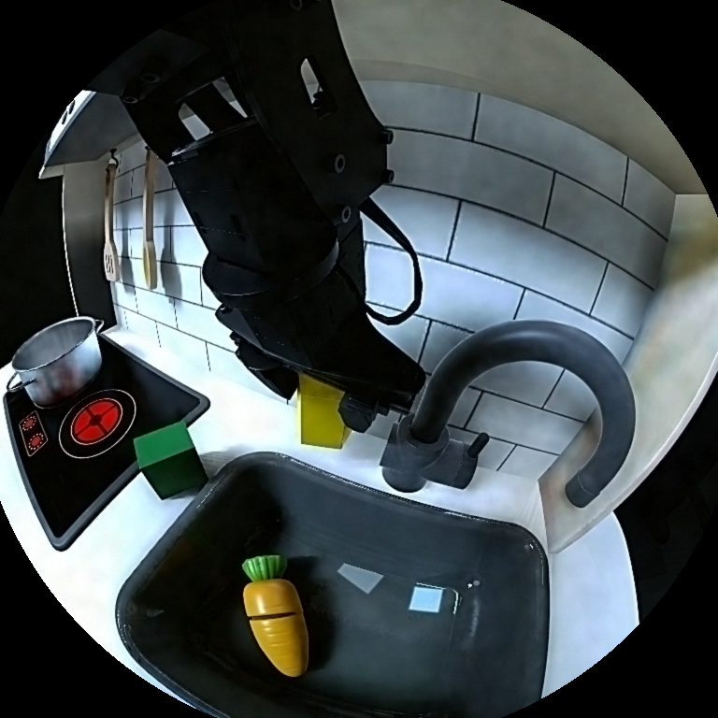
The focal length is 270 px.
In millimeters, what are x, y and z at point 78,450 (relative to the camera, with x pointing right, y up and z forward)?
(-228, -74, 120)

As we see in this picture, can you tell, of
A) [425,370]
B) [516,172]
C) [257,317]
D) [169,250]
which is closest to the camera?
[257,317]

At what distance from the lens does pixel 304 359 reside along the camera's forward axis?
3.61 inches

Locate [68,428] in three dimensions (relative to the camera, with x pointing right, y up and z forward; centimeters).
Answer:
(-26.1, -6.3, 12.9)

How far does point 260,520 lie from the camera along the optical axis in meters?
0.179

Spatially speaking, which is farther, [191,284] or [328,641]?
[191,284]

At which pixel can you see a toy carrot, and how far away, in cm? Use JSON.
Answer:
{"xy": [265, 593], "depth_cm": 10.9}

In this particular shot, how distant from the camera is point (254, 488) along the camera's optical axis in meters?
0.172

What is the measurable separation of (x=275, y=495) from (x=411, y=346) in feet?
0.499

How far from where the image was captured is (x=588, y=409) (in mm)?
143

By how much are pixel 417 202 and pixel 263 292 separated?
0.381 ft

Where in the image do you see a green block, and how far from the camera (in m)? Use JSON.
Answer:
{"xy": [168, 468], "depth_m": 0.121}

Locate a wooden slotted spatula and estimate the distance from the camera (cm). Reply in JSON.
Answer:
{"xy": [111, 266], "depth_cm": 21.4}

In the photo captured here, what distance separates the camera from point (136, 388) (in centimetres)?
19.9

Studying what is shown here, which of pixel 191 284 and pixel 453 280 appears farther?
pixel 191 284

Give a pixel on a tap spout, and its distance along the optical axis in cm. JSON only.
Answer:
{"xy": [562, 342], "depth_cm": 8.9}

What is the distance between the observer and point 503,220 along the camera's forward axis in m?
0.117

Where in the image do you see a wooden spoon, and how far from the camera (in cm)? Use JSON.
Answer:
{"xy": [150, 163], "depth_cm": 13.6}

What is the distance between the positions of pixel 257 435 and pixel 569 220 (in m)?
0.259

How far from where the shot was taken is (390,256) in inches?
5.83

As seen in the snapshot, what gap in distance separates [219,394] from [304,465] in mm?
116

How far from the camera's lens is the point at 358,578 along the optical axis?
156 millimetres

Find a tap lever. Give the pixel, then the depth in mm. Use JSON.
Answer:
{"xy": [467, 463], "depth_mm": 152}
